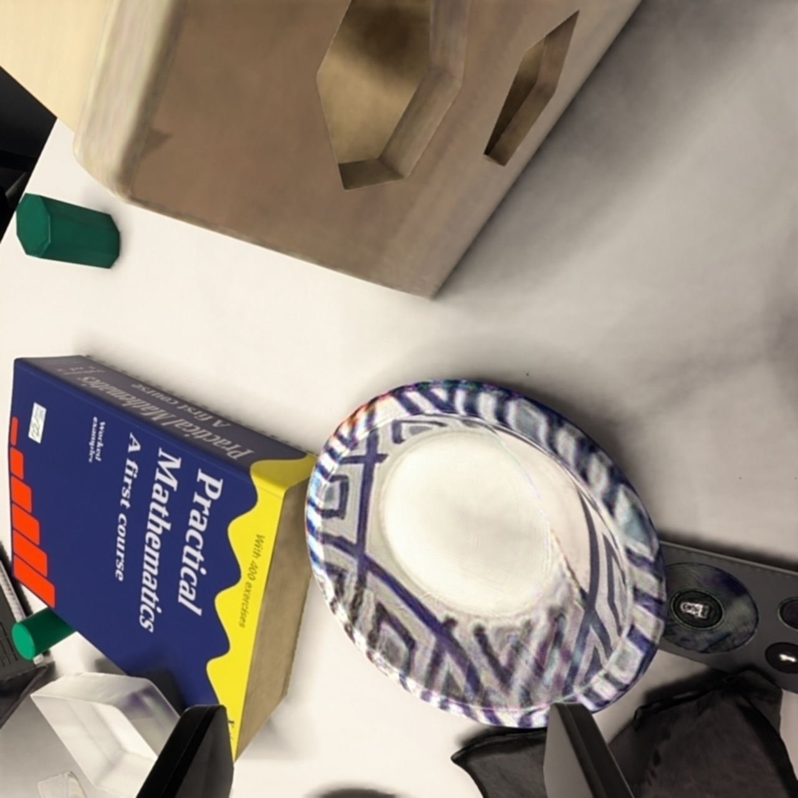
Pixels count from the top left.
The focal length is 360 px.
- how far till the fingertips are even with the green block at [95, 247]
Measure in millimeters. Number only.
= 194
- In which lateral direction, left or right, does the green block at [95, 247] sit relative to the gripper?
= left
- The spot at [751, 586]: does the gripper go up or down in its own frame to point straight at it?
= down
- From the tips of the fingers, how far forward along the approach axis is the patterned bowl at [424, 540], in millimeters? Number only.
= 110
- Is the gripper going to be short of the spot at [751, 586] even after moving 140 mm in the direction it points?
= no
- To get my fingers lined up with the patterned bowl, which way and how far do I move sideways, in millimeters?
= 16 right
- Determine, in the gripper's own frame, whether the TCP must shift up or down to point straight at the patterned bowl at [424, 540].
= down
